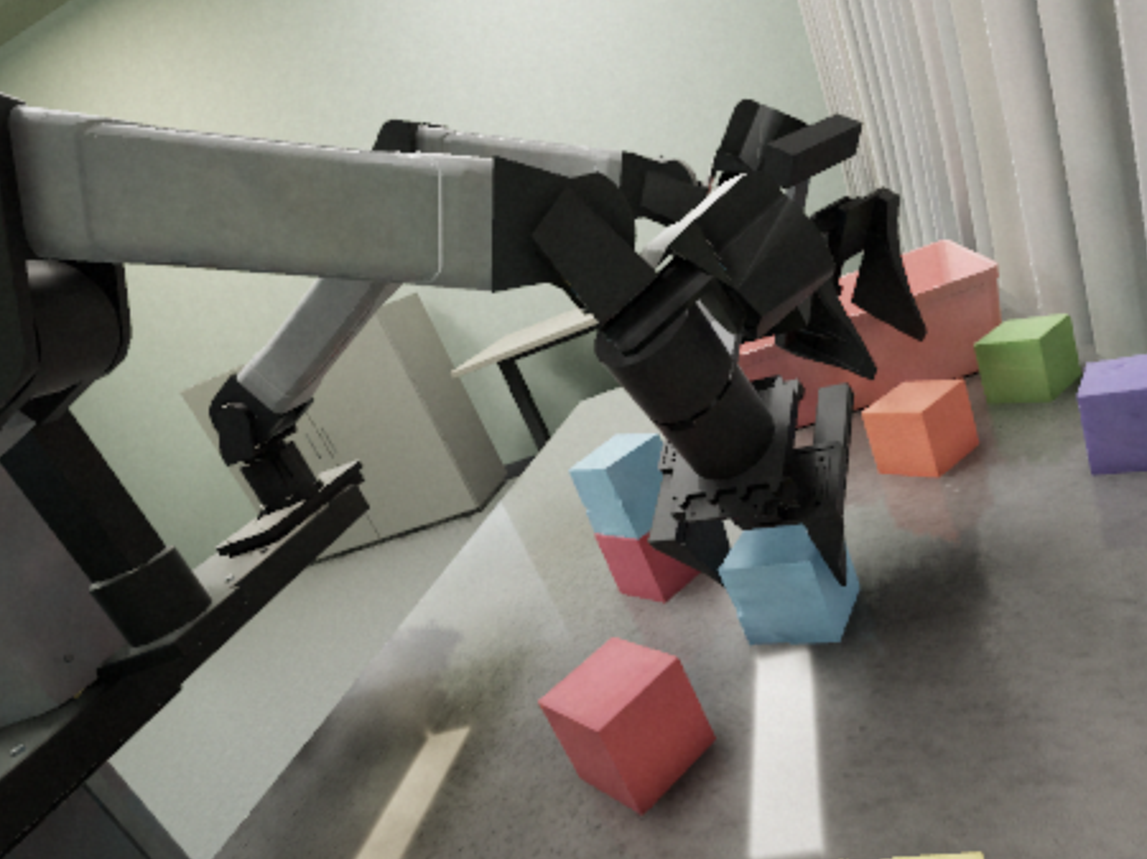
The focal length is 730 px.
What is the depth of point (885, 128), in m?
1.646
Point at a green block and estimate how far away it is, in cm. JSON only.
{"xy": [1031, 345], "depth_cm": 63.0}
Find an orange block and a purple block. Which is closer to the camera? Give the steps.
Orange block: at (911, 437), depth ≈ 59.5 cm
Purple block: at (1115, 421), depth ≈ 48.9 cm
Compare the depths: 48.9 < 59.5
Closer to the camera: purple block
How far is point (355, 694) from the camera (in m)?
0.643
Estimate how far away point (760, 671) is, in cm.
45.7
